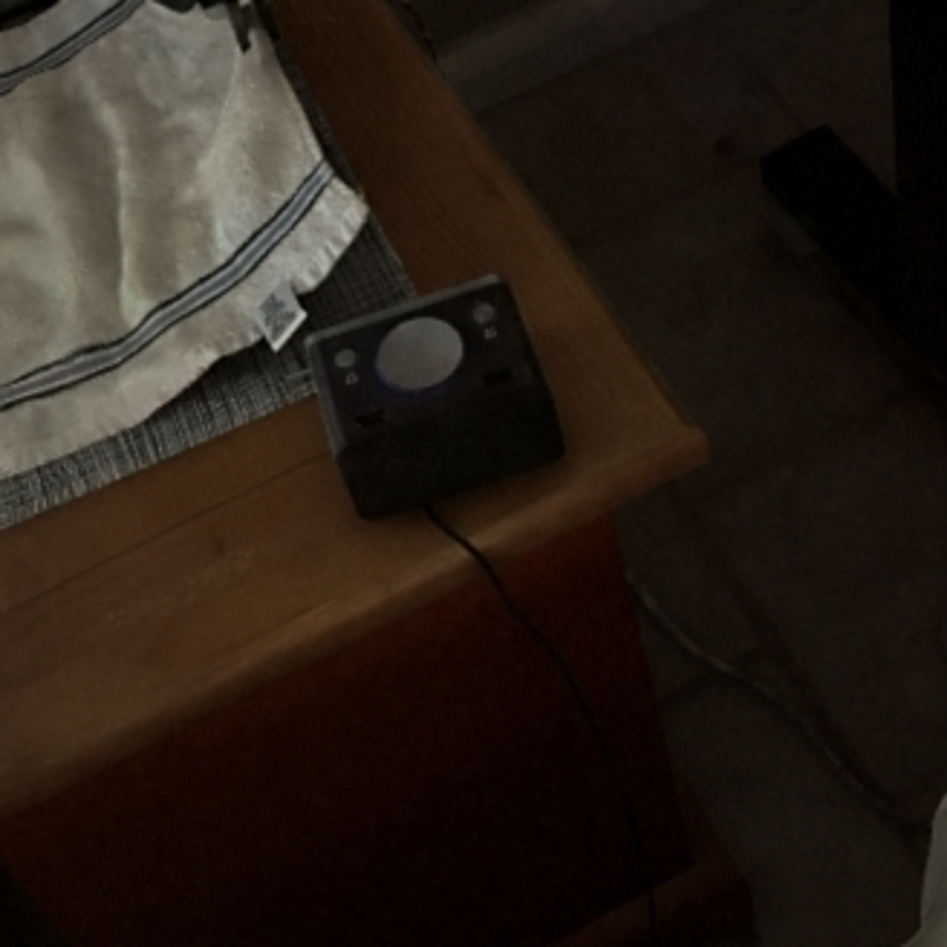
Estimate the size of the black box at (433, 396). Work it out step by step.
Real size: about 9.8 cm
Endpoints: (326, 432), (539, 362)
Apparent size = sqrt((539 - 326)^2 + (432 - 362)^2) = 224 px
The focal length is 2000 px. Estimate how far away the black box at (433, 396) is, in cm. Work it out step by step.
Distance from the camera = focal length * real size / apparent size = 2000 * 9.8 / 224 = 87.5 cm
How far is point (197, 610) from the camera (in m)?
0.904
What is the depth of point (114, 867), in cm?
102.2
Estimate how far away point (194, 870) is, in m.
1.056
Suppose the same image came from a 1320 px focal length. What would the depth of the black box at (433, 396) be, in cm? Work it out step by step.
Distance from the camera = focal length * real size / apparent size = 1320 * 9.8 / 224 = 57.8 cm
